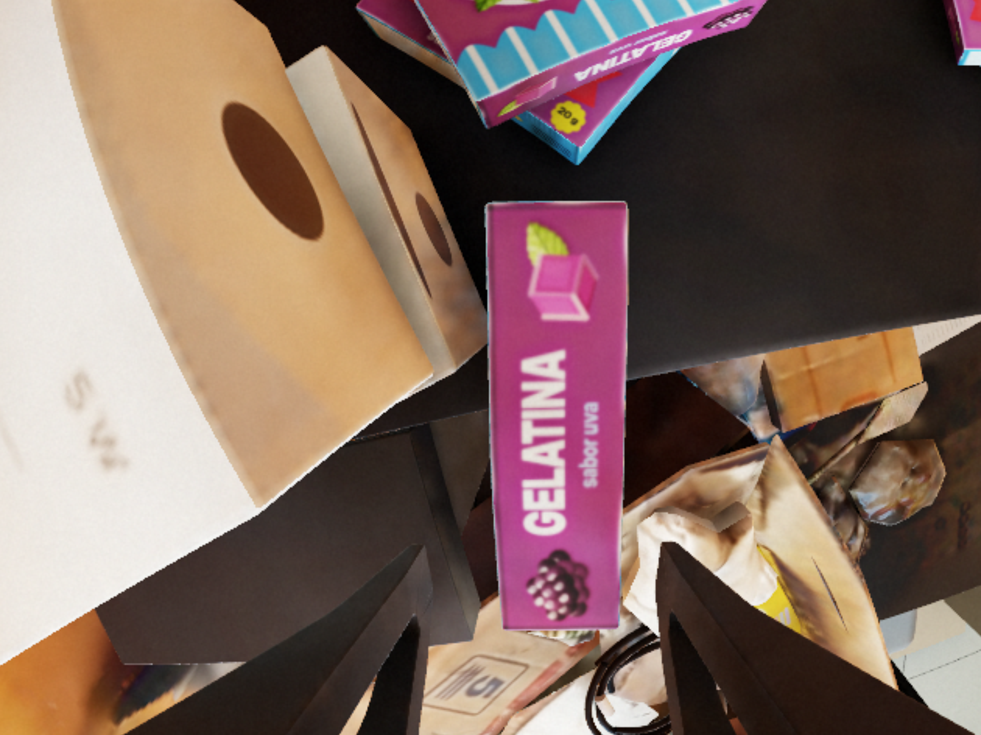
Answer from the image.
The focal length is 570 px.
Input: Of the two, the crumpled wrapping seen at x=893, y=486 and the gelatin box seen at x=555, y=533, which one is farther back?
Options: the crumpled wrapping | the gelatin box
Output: the crumpled wrapping
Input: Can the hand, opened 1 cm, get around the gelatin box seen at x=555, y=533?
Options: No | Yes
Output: No
